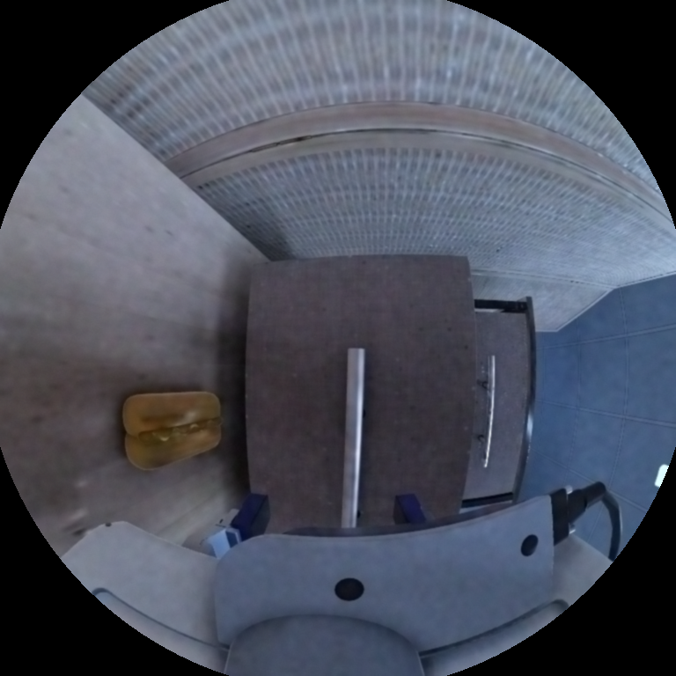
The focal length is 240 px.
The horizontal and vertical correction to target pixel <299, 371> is 1 inch to the left and 3 inches up.
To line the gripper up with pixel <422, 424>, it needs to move 3 inches to the right.
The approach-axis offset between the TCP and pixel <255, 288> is 3 inches.
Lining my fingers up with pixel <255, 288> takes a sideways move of 3 inches to the left.
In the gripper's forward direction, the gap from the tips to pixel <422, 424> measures 2 inches.
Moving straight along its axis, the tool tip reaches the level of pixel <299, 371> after 3 inches.
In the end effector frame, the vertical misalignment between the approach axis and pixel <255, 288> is 6 inches up.
